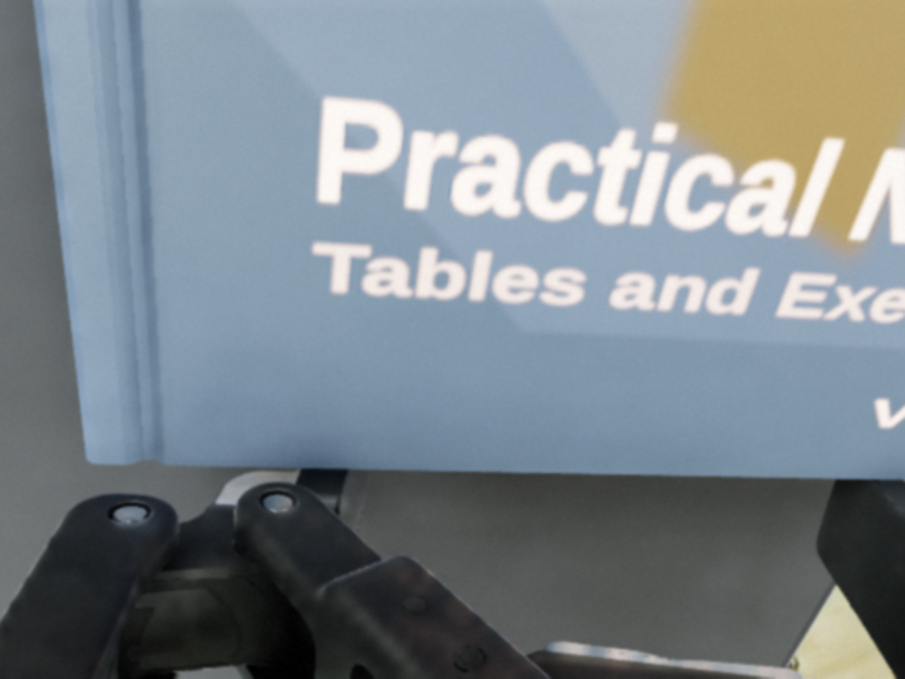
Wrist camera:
TCP correction for the surface at (758, 621): right: 56 millimetres, then down: 74 millimetres
required lateral move for the surface at (387, 503): left
depth at the surface at (747, 599): 222 millimetres
lateral correction for the surface at (747, 599): right
wrist cam up-down from the gripper axis to the surface at (387, 503): down: 23 millimetres
